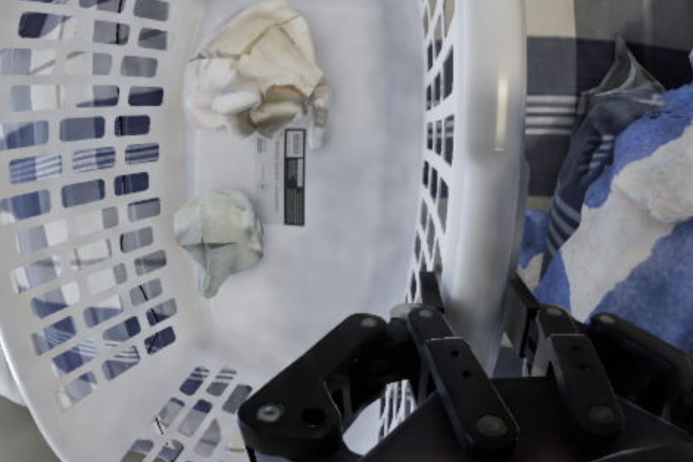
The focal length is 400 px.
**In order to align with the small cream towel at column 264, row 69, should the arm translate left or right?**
left

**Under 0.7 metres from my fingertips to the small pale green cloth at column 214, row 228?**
yes

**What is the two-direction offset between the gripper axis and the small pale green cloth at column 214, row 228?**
left by 0.213 metres and down by 0.026 metres

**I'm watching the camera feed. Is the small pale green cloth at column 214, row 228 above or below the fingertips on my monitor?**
above

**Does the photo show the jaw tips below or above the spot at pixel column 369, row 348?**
above

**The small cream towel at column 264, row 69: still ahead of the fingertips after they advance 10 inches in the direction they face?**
no

